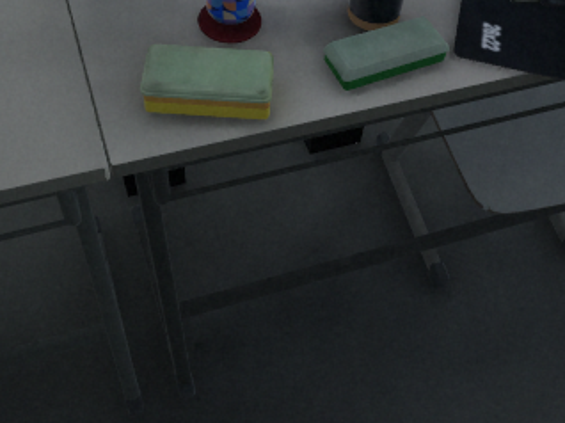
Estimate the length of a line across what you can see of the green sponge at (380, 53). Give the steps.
Physical span ≈ 15.9 cm
Edges: (330, 69), (440, 35)
Apparent span = √((440 − 330)² + (69 − 35)²) = 115 px
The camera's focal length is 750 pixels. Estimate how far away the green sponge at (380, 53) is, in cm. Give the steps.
Depth = focal length × physical span ÷ apparent span = 750 × 15.9 ÷ 115 = 103.7 cm
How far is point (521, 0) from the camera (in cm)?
112.8
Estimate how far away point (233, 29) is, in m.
1.052
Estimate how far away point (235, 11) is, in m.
1.022
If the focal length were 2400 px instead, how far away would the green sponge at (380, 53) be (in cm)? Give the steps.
Depth = focal length × physical span ÷ apparent span = 2400 × 15.9 ÷ 115 = 331.8 cm
